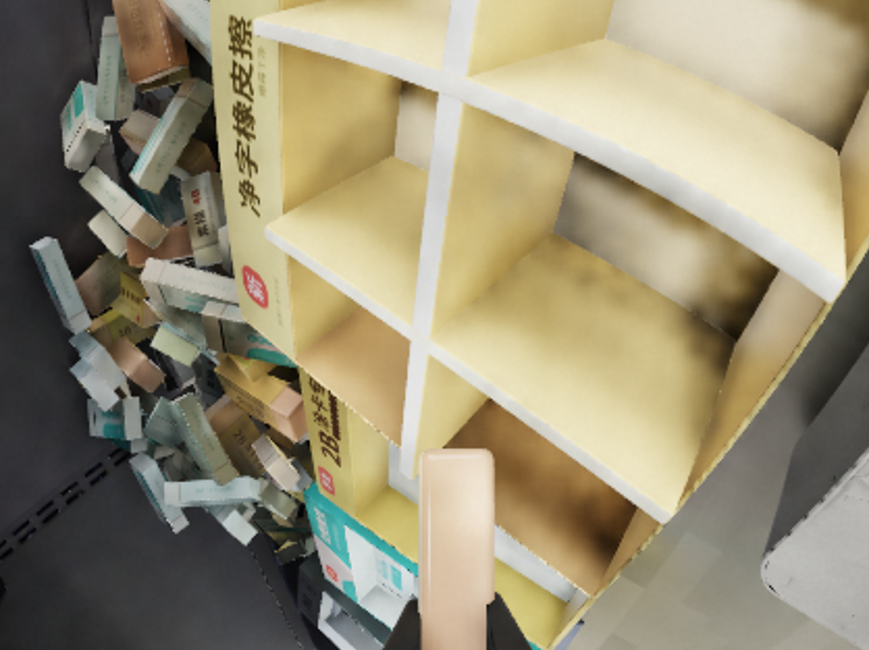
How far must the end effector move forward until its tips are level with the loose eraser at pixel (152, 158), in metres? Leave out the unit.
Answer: 0.141
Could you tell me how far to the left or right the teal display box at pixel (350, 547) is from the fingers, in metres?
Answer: left by 0.061
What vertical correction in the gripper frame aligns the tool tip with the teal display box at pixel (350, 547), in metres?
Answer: down by 0.129
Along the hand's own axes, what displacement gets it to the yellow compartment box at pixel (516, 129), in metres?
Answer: right by 0.012, up by 0.100, forward by 0.028
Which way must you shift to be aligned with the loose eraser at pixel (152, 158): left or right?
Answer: left
